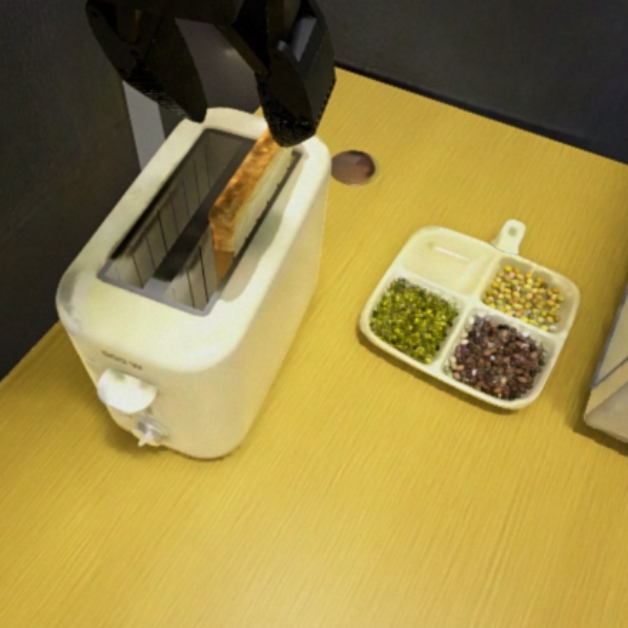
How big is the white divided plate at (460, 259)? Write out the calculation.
True size ≈ 16.8 cm
Opposite edges: (395, 258), (563, 342)
Size in the image = sqrt((563 - 395)^2 + (342 - 258)^2) = 188 px
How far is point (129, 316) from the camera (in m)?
0.33
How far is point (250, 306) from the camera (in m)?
0.33
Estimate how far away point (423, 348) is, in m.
0.49
